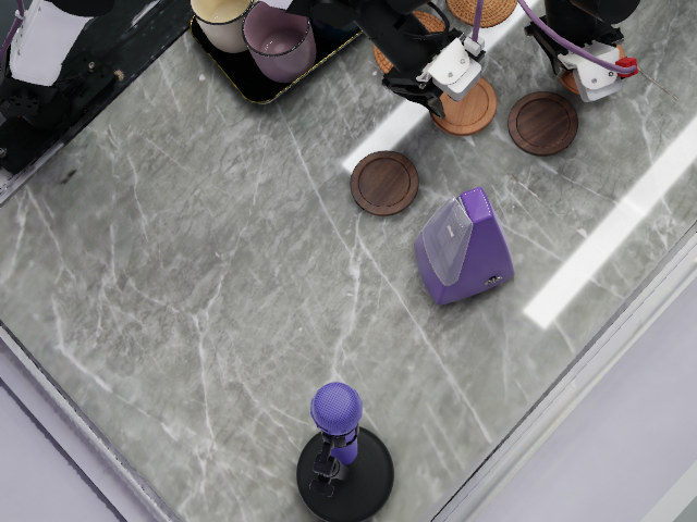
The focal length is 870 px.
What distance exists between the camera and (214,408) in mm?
1099

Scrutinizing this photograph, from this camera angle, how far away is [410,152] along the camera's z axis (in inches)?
45.72

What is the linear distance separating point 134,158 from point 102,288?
18.9 centimetres

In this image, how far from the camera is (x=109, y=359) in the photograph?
1134 mm

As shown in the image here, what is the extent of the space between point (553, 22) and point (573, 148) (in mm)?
191

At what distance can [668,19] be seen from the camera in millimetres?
1168

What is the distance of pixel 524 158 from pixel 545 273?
15.8 cm

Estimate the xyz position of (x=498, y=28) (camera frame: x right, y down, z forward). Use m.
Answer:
(0.206, -0.320, 1.196)

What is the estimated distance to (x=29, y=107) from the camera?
1.129 m

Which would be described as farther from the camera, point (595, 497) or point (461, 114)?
point (461, 114)

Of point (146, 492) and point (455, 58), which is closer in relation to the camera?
point (455, 58)

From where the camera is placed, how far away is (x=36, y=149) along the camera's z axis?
121.1 cm

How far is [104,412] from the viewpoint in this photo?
111.5 cm

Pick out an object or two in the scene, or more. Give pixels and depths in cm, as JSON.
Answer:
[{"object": "dark brown coaster", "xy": [551, 131], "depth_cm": 113.9}, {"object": "purple microphone", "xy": [337, 400], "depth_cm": 80.4}, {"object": "purple metronome", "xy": [488, 246], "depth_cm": 97.5}]

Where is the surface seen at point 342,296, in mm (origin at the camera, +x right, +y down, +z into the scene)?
(-8, 46, 1118)

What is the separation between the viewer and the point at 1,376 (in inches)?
46.51

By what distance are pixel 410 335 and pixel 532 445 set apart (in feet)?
0.652

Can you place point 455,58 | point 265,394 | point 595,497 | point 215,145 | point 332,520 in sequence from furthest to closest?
point 215,145, point 265,394, point 332,520, point 455,58, point 595,497
